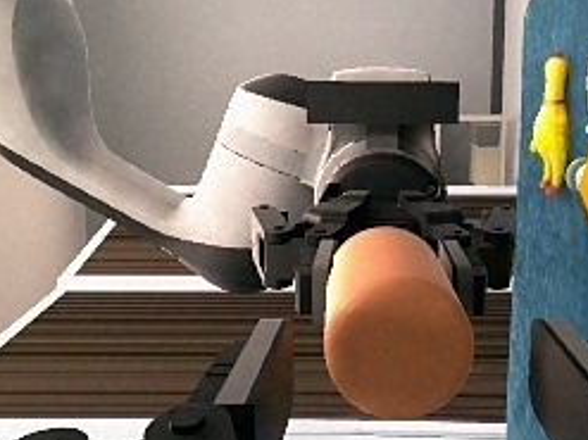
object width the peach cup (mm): 35
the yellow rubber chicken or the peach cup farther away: yellow rubber chicken
